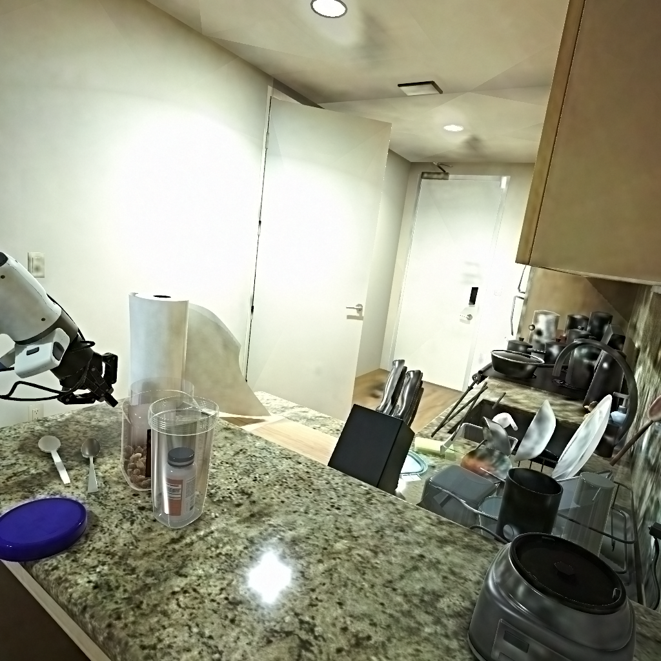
farther of the clear plastic container at 178,497 and the spot at 287,609 - the clear plastic container at 178,497
Euclidean distance the knife block at 379,459 to the metal spoon at 91,450 - 57.8 cm
the spot at 566,350 → the clear plastic container at 178,497 length - 130.1 cm
farther from viewpoint the white spoon at 48,446 vs the spot at 566,350 - the spot at 566,350
depth to the knife block at 379,459 - 91.6 cm
closest between the metal spoon at 91,450 and the spot at 93,540 - the spot at 93,540
nearer the camera, the spot at 213,350 or the spot at 370,413 - the spot at 370,413
3D distance between the white spoon at 48,446 and the spot at 93,540 - 31.9 cm
